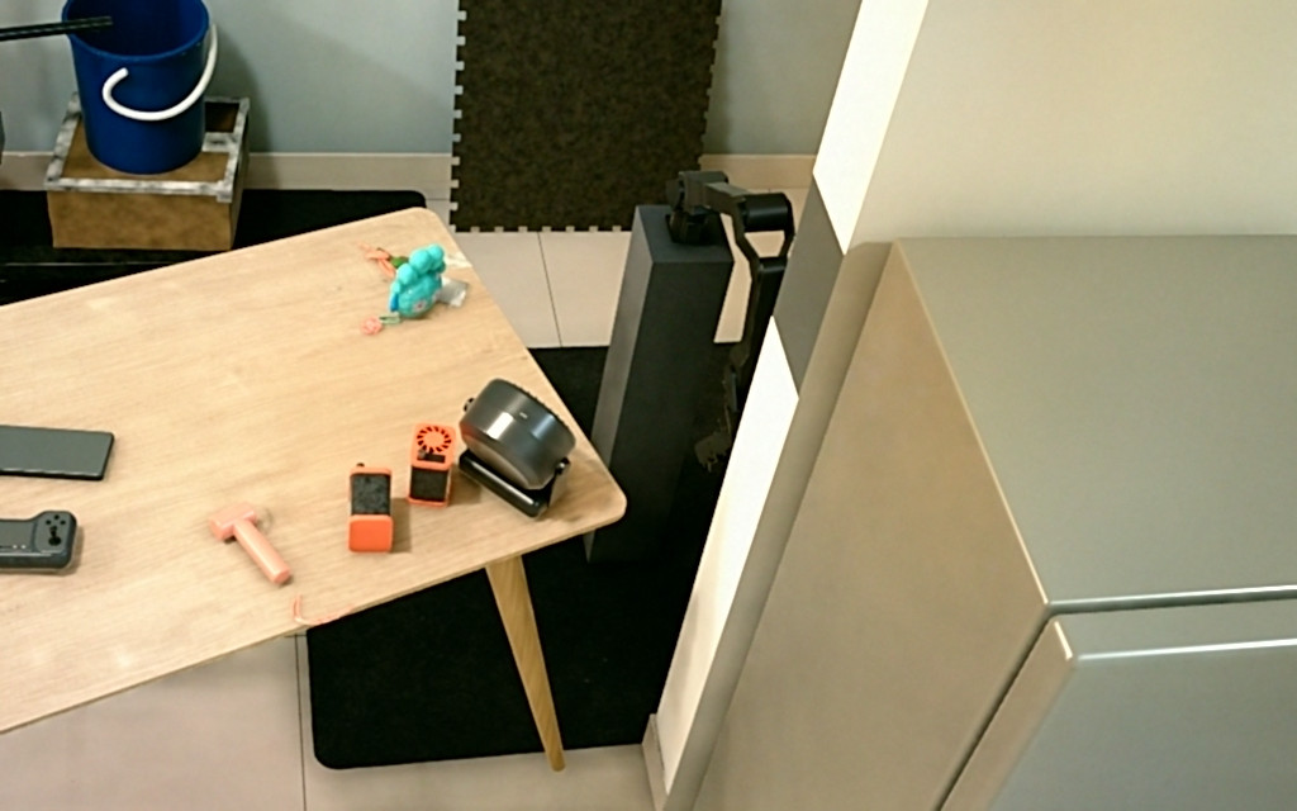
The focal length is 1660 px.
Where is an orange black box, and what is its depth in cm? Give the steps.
Pixel: (366, 527)
Edge pixels: (370, 467), (370, 552)
Size in pixels = 552 − 467 = 85 px
True size ≈ 11.5 cm
Distance from the camera = focal length × true size ÷ size in pixels = 1660 × 11.5 ÷ 85 = 224.6 cm
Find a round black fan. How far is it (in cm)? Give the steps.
Pixel: (494, 435)
Edge pixels: (463, 410), (567, 481)
Size in pixels = √((567 − 463)² + (481 − 410)²) = 126 px
True size ≈ 17.8 cm
Distance from the camera = focal length × true size ÷ size in pixels = 1660 × 17.8 ÷ 126 = 234.5 cm
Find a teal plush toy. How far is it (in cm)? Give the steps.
Pixel: (417, 278)
Edge pixels: (411, 315), (424, 249)
Size in pixels = √((424 − 411)² + (315 − 249)²) = 67 px
True size ≈ 10.9 cm
Distance from the camera = focal length × true size ÷ size in pixels = 1660 × 10.9 ÷ 67 = 270.1 cm
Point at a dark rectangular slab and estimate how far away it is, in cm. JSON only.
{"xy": [51, 447], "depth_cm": 228.4}
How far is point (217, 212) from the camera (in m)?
3.421
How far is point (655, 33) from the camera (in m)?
3.691
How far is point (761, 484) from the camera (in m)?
2.272
